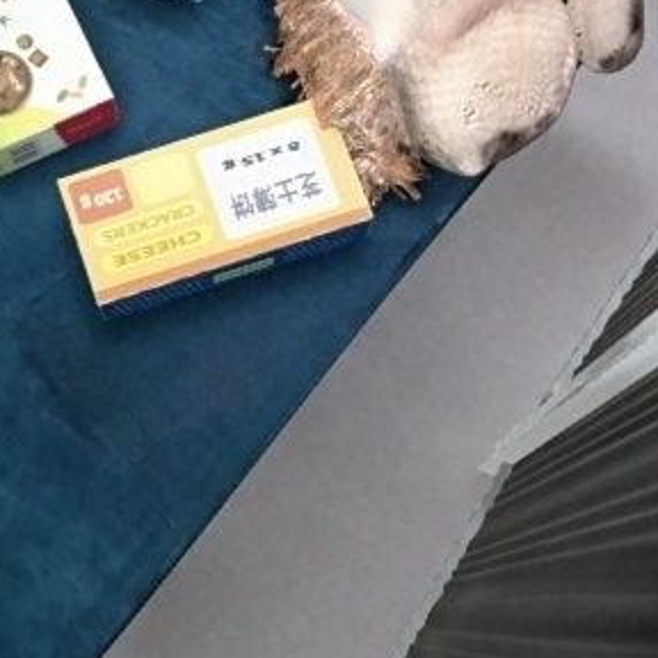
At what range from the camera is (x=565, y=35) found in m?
0.908

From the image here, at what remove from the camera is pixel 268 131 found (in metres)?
0.898

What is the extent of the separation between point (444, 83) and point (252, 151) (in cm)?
13.9

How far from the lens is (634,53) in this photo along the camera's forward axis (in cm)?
92.0

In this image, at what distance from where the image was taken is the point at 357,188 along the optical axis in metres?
0.893

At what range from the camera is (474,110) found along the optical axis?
0.882 metres

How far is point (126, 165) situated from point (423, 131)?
204mm

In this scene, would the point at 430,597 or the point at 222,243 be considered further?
the point at 430,597

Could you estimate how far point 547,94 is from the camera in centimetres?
90.2

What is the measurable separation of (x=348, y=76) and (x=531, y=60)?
0.126 meters

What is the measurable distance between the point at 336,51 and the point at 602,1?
19.0 cm

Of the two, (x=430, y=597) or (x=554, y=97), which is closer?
(x=554, y=97)

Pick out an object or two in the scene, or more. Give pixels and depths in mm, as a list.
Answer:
- cookie box [26, 113]: 888 mm

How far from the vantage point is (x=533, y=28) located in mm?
899

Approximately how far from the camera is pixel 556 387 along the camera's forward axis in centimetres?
151.1

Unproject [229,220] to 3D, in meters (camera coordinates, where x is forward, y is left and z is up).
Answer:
(0.881, 0.068, 0.074)

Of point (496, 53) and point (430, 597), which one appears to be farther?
point (430, 597)

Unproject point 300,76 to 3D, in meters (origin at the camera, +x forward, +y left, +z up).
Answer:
(0.939, 0.021, 0.183)
